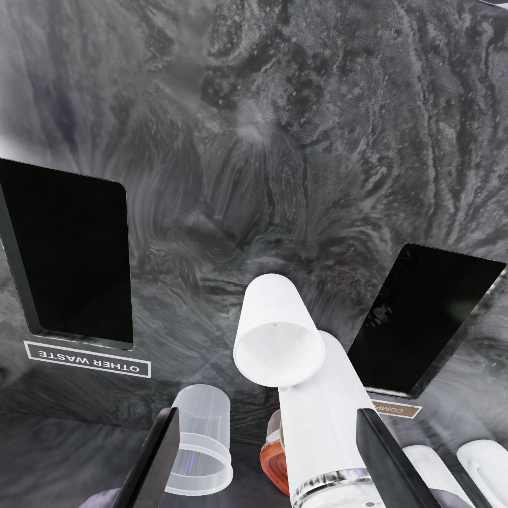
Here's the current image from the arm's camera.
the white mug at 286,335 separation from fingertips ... 4 inches
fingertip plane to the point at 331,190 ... 3 inches
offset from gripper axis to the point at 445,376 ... Right by 11 inches / down by 4 inches
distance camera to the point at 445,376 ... 10 inches
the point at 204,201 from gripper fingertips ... 7 inches
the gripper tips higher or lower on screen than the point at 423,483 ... Higher
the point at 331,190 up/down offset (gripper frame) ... Up by 5 inches
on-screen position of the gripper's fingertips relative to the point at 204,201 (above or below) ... Below
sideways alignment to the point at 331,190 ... Right by 3 inches
